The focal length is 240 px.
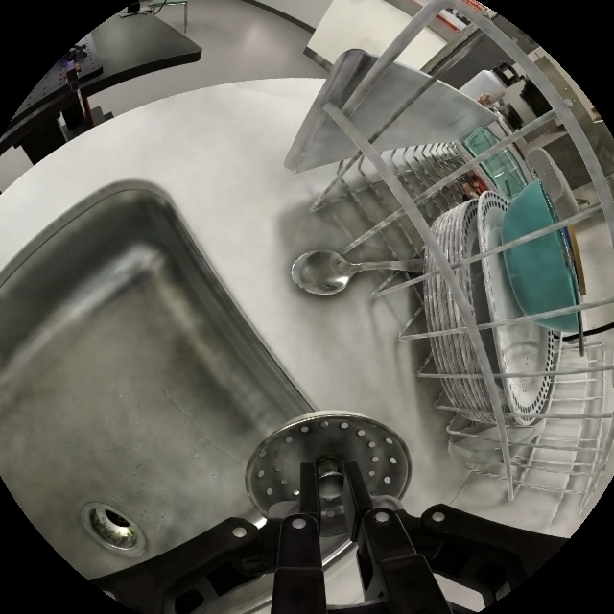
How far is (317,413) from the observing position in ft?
0.33

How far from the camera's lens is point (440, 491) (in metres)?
0.21

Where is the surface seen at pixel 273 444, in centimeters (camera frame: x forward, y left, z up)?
(10.8, 1.7, -6.9)

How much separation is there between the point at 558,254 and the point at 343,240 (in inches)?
7.66

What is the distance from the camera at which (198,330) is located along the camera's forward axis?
0.871ft

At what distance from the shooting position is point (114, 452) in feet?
0.65

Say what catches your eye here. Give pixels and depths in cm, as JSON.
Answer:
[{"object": "steel spoon", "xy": [309, 276], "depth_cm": 18.4}, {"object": "white dish rack", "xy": [356, 91], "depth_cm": 8.6}]

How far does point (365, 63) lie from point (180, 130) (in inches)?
7.09

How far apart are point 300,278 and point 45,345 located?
336 mm

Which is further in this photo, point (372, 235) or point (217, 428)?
point (217, 428)

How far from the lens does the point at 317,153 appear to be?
155 mm

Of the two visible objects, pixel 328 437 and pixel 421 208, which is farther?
pixel 421 208

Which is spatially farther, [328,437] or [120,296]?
[120,296]

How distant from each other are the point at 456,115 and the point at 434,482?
456mm

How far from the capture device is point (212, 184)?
16.9 cm

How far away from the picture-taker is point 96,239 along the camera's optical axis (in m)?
0.17

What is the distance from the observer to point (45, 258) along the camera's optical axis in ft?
0.41

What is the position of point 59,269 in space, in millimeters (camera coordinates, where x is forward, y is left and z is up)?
(150, 250, 38)
